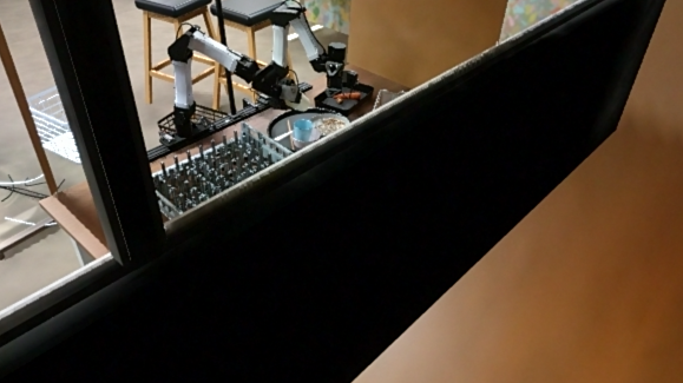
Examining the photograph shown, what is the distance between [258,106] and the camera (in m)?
2.452

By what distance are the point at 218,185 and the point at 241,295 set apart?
0.693 metres

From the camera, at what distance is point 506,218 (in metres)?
2.822

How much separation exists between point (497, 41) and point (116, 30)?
5.561 feet

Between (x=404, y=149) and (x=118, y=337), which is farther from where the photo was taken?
(x=404, y=149)

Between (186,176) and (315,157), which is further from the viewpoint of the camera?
(186,176)

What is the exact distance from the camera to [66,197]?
76.33 inches

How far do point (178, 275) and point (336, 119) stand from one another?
1329 millimetres

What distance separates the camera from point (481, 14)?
223.7cm

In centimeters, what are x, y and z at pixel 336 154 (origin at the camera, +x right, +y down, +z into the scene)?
(-1.3, -10.3, 155.2)

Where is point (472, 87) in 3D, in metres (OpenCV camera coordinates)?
(0.453, -0.359, 1.902)

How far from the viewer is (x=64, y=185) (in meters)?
3.196

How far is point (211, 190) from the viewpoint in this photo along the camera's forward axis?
189.6 centimetres

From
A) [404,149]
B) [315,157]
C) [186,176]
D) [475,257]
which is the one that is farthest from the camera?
[475,257]

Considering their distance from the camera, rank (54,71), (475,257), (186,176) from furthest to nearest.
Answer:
(475,257) > (186,176) > (54,71)

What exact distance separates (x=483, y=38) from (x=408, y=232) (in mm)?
904

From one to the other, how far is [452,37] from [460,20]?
0.084 meters

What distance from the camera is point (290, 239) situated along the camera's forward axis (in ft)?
4.749

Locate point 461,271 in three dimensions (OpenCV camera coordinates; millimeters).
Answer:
(582, 388, 2653)

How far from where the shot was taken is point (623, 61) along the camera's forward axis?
3.188 m

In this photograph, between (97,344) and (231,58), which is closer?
(97,344)

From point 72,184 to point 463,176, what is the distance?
2.301m

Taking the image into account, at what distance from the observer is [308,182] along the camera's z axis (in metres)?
1.447
